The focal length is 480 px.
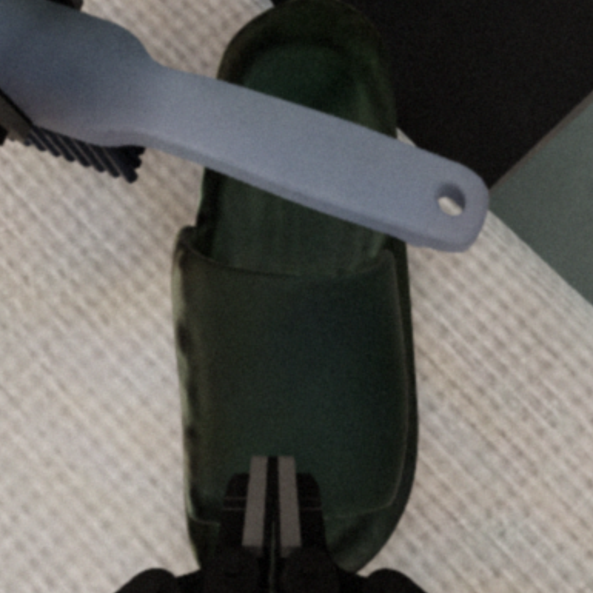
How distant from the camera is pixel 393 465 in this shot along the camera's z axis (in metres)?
0.193

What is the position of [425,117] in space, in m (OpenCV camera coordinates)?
(0.136, -0.187, 0.534)

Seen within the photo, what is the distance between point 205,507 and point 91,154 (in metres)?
0.146

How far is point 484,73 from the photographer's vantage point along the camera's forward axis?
42.5 cm

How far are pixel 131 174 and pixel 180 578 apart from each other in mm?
146

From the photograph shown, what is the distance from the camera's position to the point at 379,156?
153 mm

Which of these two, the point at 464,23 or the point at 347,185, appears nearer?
the point at 347,185

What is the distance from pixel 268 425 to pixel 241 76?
17.4cm

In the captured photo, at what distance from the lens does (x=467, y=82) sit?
1.472 feet

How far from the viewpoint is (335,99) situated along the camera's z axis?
0.817 ft

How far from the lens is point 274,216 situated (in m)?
0.238

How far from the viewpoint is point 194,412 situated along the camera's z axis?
0.614ft

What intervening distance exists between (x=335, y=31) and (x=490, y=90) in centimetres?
23.4

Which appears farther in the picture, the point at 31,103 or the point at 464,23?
the point at 464,23

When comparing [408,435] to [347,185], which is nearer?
[347,185]

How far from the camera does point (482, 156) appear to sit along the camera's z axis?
49.8 cm

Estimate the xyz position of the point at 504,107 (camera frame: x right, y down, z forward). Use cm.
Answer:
(17.6, -15.9, 43.1)
